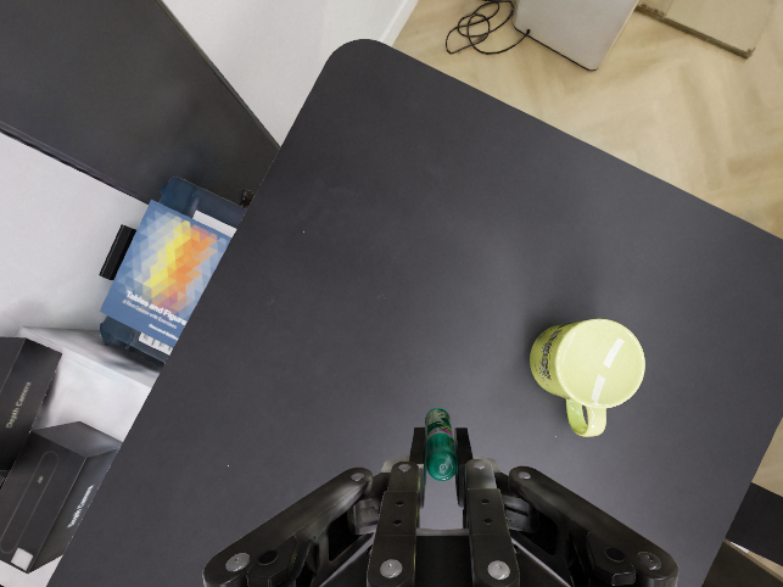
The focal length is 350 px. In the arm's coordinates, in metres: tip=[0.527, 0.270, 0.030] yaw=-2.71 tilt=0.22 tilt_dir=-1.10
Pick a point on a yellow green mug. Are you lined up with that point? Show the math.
Yellow green mug: pixel (569, 353)
Going straight down, the gripper lands at: (442, 412)
Offset right in the picture ≈ 0.119 m
Offset up in the picture ≈ 0.048 m
Picture right, in the arm's axes = (cos(yaw), sin(yaw)) = (cos(-2.71), sin(-2.71)) = (-0.908, -0.418)
Picture up, in the arm's axes = (-sin(yaw), cos(yaw)) = (0.418, -0.908)
Move = offset right × picture right + offset up × picture up = 0.119 × (-0.908, -0.418) + 0.048 × (0.418, -0.908) = (-0.088, -0.093) m
Target = tip + move = (0.527, 0.270) + (-0.088, -0.093) = (0.439, 0.177) m
Length of the move = √((-0.088)² + (-0.093)²) = 0.128 m
Lined up (within 0.02 m)? 0.128 ≥ 0.02, so no
